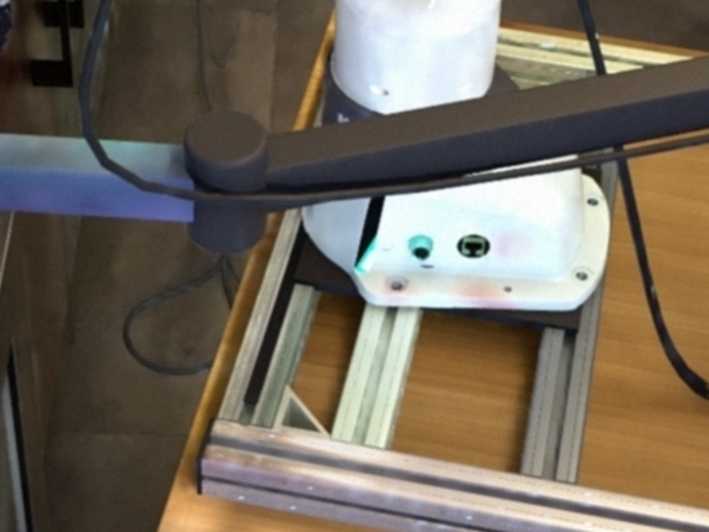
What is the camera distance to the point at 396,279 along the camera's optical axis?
1288 millimetres

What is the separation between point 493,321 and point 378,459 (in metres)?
0.15

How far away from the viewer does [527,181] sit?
1.25 meters

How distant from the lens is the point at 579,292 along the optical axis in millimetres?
1285

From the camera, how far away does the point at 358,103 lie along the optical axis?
3.991 ft

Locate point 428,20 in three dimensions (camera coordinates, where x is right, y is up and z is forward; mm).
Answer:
(47, 156, 1157)

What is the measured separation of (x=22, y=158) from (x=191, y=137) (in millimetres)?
67

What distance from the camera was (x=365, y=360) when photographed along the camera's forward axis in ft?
4.09

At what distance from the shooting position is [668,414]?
4.175 ft

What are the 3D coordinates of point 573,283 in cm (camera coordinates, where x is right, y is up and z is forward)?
(15.5, -1.2, 129.0)

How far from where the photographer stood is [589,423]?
126.3cm

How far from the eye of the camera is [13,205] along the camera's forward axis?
2.360ft

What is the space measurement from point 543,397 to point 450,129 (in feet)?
1.72

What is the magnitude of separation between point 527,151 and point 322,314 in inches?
23.15

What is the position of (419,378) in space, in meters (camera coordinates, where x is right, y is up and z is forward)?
(0.046, -0.080, 1.285)

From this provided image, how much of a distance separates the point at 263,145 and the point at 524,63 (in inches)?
32.38

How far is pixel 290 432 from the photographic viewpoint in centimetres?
119.9
